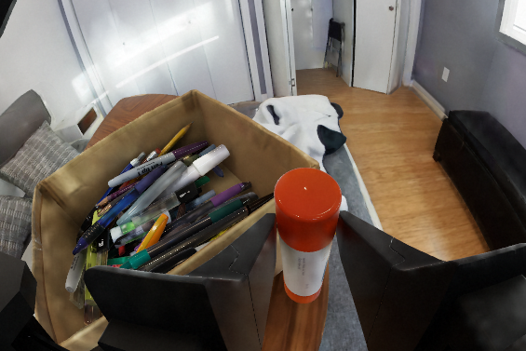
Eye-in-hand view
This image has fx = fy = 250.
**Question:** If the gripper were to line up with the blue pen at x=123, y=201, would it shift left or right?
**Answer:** Left

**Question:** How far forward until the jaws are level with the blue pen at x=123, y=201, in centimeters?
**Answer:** 9.9 cm

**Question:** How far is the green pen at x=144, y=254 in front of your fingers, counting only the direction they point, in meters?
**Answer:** 0.042 m

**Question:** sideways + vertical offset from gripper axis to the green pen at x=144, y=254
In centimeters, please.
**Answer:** 11.9 cm left, 5.9 cm down

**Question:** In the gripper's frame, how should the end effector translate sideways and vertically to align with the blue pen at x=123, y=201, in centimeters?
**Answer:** 17.3 cm left, 4.0 cm down

